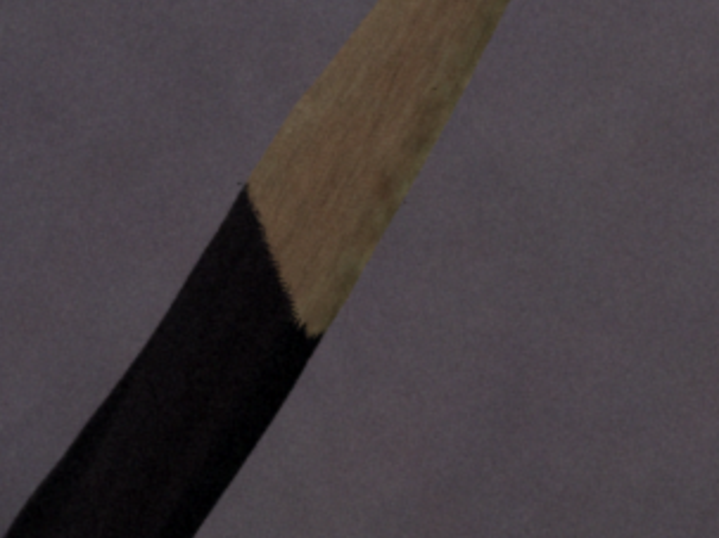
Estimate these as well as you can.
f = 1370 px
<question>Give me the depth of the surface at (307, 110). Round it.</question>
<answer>6 in</answer>
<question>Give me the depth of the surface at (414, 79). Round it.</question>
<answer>4 in</answer>
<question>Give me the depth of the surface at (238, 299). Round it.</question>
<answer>5 in</answer>
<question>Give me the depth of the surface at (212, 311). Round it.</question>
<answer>6 in</answer>
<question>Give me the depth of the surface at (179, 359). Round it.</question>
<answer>6 in</answer>
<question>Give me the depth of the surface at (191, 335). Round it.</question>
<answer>6 in</answer>
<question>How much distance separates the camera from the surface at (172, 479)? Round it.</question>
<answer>5 in</answer>
